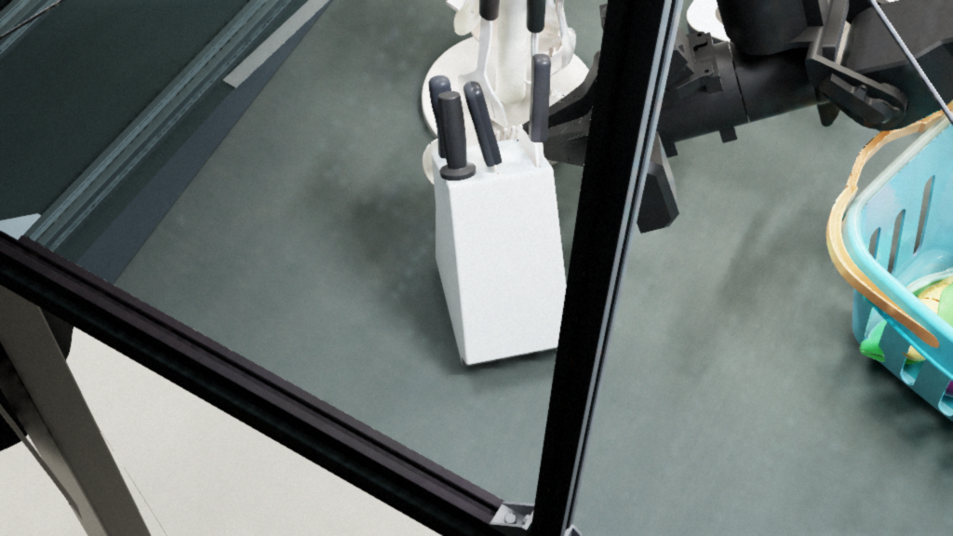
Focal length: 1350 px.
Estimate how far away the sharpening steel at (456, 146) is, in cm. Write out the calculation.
Real size ~ 5.7 cm
Edge pixels: (455, 91), (458, 180)
Size in pixels = sqrt((458 - 455)**2 + (180 - 91)**2) = 89 px
Depth = focal length * real size / size in pixels = 1350 * 5.7 / 89 = 86.5 cm
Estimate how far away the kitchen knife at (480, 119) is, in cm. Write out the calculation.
Real size ~ 6.3 cm
Edge pixels: (469, 81), (497, 173)
Size in pixels = sqrt((497 - 469)**2 + (173 - 81)**2) = 96 px
Depth = focal length * real size / size in pixels = 1350 * 6.3 / 96 = 88.6 cm
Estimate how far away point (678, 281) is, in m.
0.981
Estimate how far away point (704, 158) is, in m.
1.043
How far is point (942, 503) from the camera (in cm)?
88.8
